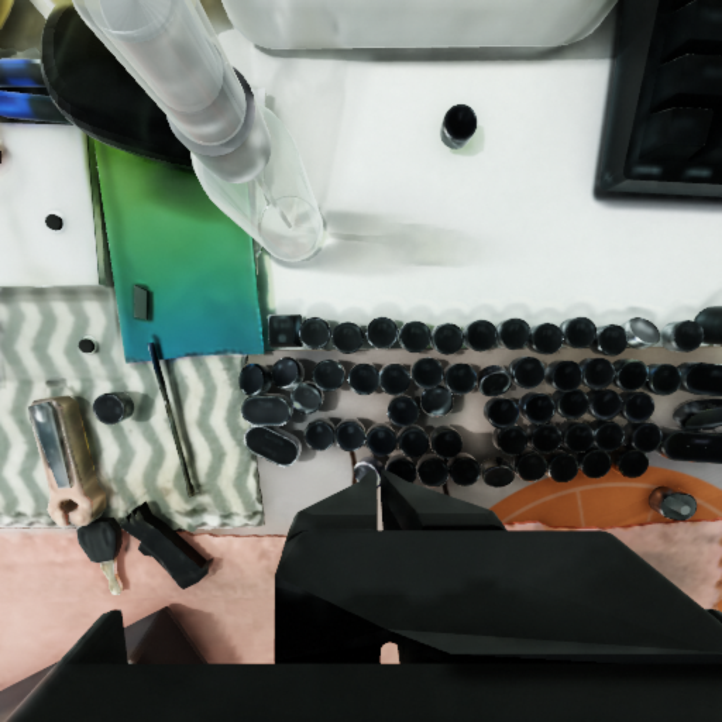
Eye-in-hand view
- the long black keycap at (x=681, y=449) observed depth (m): 0.145
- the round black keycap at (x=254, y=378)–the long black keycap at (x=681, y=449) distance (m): 0.229
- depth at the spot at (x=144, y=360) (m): 0.143
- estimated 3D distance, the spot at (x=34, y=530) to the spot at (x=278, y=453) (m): 0.154
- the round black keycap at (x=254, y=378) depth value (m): 0.137
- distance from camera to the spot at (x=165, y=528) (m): 0.153
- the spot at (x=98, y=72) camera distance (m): 0.109
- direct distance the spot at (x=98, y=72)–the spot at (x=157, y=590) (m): 0.258
